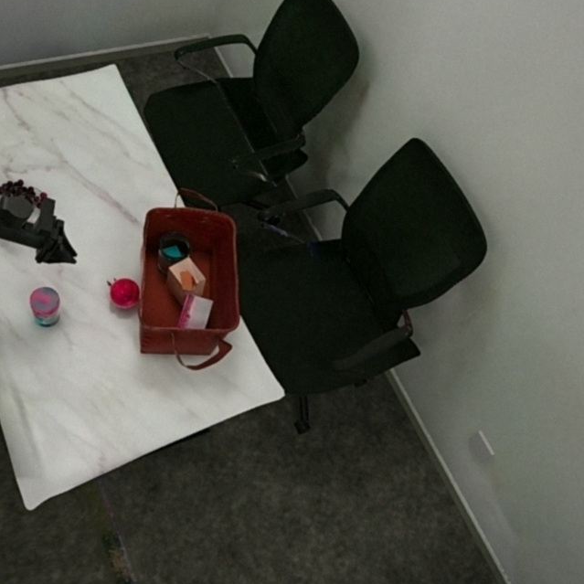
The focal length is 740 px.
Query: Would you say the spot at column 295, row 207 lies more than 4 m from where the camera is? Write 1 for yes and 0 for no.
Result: 0
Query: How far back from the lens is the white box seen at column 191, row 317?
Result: 1.9 m.
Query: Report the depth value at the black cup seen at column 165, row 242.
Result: 2.0 m.
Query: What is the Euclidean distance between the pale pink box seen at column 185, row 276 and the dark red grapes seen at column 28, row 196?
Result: 0.5 m.
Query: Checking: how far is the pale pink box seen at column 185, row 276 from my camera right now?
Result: 2.0 m.
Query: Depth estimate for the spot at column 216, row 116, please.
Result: 2.8 m.
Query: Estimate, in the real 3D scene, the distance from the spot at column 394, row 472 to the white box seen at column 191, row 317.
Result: 1.2 m.
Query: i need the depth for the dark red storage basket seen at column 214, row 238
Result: 2.1 m.
